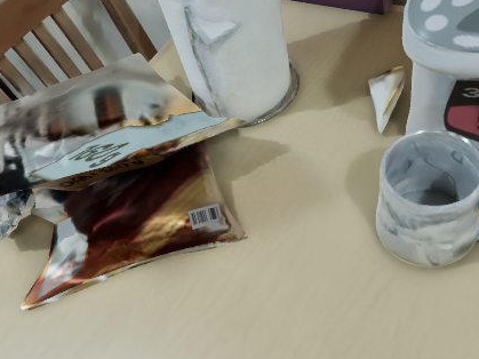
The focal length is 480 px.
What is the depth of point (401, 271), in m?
0.505
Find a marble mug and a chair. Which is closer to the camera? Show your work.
Marble mug: pixel (454, 182), depth ≈ 52.2 cm
Chair: pixel (0, 34), depth ≈ 80.4 cm
Depths: 52.2 < 80.4
Answer: marble mug
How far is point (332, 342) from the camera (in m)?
0.477
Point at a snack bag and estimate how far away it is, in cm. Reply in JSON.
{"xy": [57, 138], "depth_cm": 56.5}
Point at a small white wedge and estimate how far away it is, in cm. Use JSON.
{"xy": [390, 94], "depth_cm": 59.8}
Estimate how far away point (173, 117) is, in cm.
60.2
